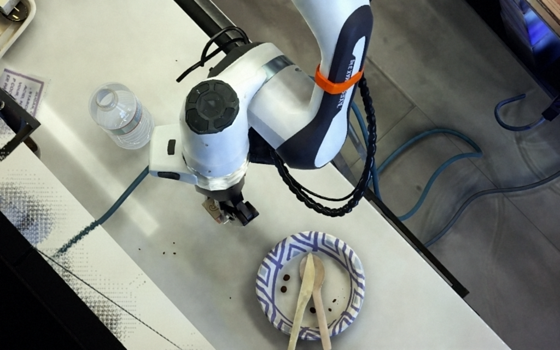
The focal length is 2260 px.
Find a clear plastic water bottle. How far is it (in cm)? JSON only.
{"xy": [123, 115], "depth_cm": 306.0}
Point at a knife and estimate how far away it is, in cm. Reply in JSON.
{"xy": [307, 286], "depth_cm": 310.8}
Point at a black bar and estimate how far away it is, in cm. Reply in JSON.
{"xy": [459, 287], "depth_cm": 321.8}
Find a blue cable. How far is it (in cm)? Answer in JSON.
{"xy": [474, 146], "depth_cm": 401.4}
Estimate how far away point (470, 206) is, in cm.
400.5
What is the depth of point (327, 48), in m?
2.737
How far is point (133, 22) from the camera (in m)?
3.254
